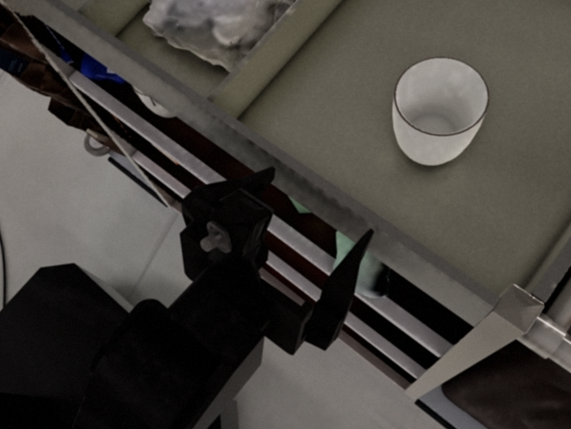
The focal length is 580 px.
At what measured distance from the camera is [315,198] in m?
0.525

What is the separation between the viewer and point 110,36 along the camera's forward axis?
58.4cm

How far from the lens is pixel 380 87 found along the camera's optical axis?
607mm

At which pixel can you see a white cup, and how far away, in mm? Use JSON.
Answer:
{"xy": [457, 110], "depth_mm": 566}

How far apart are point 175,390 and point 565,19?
540 millimetres

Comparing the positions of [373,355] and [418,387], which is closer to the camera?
[418,387]

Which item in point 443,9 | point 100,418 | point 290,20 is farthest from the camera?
point 443,9

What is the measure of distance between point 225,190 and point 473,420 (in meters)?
1.046

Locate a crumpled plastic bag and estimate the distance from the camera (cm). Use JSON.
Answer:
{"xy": [224, 20], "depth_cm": 60.8}

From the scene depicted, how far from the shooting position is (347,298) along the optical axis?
370mm

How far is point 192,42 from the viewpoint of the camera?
613 mm

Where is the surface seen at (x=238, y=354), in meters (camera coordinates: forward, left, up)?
(0.348, 0.028, -0.083)

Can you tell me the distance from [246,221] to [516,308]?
247mm

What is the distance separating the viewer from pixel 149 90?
2.016ft

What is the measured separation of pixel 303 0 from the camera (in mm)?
582

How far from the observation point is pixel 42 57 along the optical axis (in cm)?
96.4

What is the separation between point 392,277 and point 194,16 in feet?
1.326

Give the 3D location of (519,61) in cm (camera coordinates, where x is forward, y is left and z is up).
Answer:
(60.0, -23.7, 15.5)

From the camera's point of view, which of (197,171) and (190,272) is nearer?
(190,272)

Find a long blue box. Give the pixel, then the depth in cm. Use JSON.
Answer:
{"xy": [5, 61], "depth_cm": 109.9}
